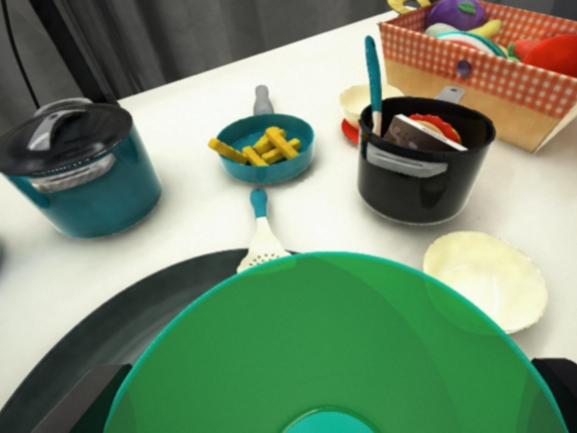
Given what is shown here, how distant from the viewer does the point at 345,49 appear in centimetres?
62.2

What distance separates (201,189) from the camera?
36.8cm

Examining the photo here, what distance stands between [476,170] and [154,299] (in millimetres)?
270

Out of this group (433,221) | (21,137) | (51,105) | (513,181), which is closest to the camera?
(433,221)

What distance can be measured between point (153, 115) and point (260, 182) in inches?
9.42

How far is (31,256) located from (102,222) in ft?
0.240

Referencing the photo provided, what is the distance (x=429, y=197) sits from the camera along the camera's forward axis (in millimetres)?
256

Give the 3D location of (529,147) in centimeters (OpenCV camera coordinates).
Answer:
(28.4, -8.1, 35.5)

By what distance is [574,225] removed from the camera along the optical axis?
0.282 m

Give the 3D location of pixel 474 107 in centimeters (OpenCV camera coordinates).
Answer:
(23.0, -13.4, 38.0)

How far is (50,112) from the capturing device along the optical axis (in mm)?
339

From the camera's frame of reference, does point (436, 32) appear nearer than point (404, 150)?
No

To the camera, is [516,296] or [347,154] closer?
[516,296]

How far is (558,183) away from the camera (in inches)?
12.63

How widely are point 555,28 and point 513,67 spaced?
0.562ft

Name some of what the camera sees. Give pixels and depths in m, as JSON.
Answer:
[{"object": "black pot lid", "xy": [78, 124], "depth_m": 0.304}, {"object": "teal handled utensil", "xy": [376, 69], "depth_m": 0.297}, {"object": "teal pot", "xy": [103, 194], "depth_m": 0.301}]

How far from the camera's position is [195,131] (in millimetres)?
454

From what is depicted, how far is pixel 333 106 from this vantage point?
47.2cm
